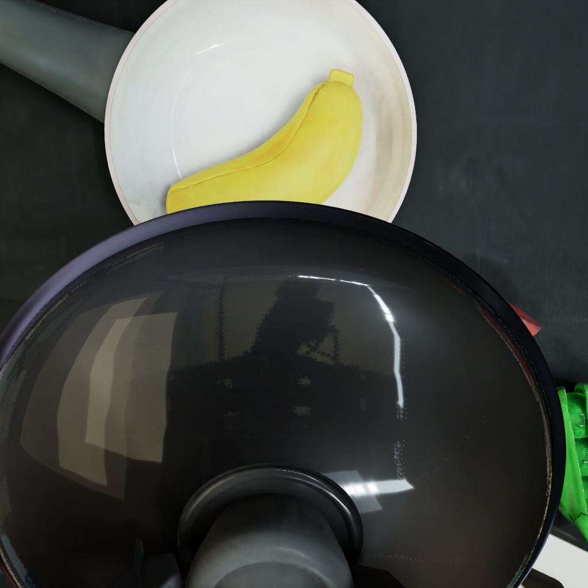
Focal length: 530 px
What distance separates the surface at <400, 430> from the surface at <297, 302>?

About 2.9 cm.

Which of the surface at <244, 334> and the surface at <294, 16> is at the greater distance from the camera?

The surface at <294, 16>.

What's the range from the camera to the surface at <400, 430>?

About 9.1 cm.

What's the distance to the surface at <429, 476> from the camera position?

About 9.4 cm.

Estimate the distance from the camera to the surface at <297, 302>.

About 8.5 cm.

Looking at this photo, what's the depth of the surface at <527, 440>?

About 9.6 cm.

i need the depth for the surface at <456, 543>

About 9.9 cm.

